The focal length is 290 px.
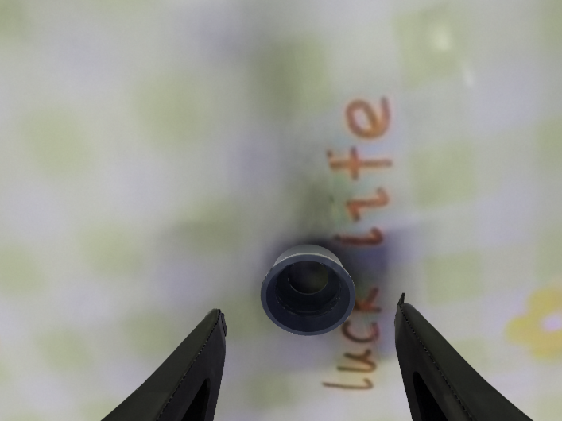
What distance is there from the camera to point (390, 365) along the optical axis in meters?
0.14

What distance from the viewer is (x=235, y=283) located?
130 millimetres

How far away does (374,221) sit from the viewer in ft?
0.37

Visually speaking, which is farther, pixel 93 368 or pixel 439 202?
pixel 93 368

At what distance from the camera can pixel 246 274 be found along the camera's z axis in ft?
0.42

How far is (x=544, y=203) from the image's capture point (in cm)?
10.5

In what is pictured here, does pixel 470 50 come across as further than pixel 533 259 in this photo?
No

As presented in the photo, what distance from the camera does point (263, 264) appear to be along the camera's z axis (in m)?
0.12

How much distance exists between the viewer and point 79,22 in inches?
3.98

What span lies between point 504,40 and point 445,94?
0.077 ft

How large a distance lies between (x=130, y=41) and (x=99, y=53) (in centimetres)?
1.2

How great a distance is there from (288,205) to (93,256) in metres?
0.09

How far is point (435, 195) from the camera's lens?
108 mm

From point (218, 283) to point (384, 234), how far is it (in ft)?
0.24

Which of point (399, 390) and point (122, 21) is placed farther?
point (399, 390)

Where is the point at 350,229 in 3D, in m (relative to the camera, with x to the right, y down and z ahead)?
(0.029, 0.008, 0.116)

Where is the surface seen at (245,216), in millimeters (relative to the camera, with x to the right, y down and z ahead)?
(-14, 2, 119)
